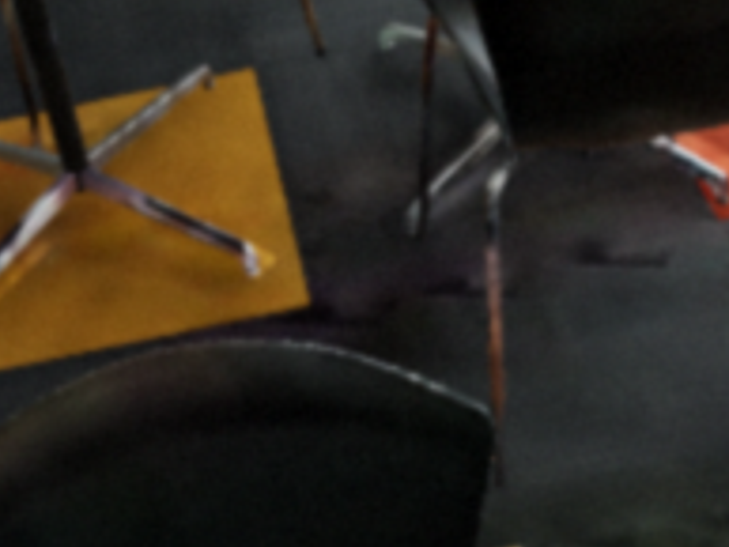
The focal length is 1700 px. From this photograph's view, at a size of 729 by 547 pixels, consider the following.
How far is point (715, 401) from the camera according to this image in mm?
2304

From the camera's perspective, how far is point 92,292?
101.77 inches

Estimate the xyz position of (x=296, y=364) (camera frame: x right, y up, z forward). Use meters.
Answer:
(-0.054, -0.070, 1.317)

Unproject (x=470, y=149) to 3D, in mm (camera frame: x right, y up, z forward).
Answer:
(160, 193, 2632)

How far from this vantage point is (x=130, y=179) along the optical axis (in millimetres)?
2774

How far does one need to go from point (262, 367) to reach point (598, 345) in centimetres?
115.2

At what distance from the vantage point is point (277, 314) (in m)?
2.508

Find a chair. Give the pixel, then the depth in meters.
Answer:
[632, 50], 1.867 meters

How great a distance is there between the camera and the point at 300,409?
1.336 meters

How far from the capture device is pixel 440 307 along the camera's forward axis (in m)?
2.485

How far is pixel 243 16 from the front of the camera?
10.102ft

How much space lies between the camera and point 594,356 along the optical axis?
2384 millimetres
